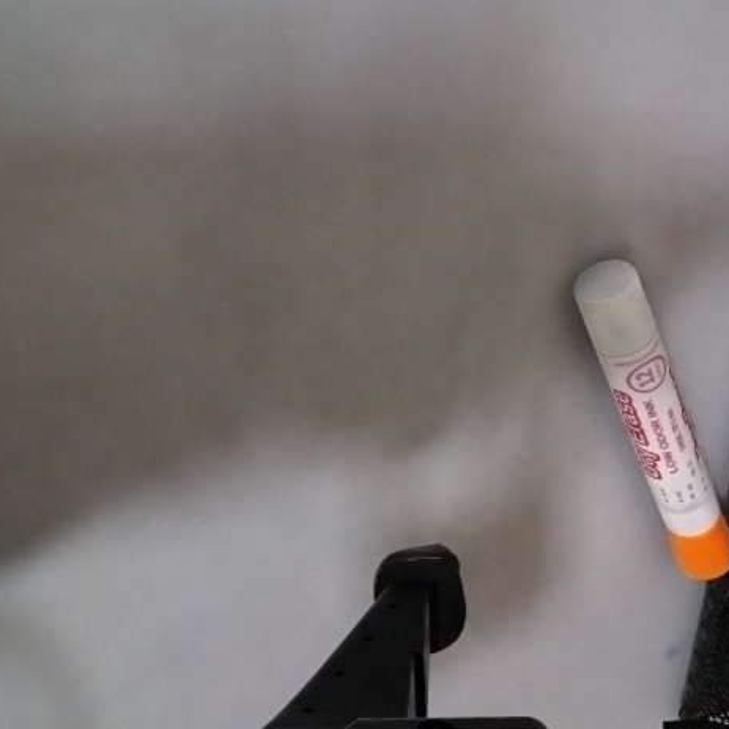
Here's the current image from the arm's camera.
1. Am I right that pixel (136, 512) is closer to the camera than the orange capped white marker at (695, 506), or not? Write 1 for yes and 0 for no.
1
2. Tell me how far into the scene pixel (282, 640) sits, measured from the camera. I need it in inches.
8.9 in
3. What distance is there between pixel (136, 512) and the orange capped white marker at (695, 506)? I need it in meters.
0.153 m
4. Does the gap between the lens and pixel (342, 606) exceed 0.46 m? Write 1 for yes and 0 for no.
0
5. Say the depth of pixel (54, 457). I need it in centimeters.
18.2 cm
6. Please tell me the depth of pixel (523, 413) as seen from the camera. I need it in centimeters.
23.9 cm
